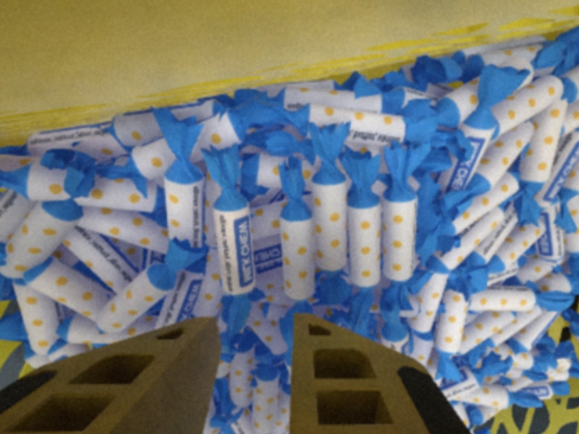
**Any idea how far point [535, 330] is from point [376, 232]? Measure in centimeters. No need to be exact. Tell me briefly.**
Point [376, 232] lies at a distance from point [535, 330] of about 13 centimeters.

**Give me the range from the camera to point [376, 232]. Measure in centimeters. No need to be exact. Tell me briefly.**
The estimated depth of point [376, 232] from the camera is 11 centimeters.

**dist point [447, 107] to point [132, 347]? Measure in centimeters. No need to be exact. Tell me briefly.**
The vector from point [447, 107] to point [132, 347] has a length of 12 centimeters.

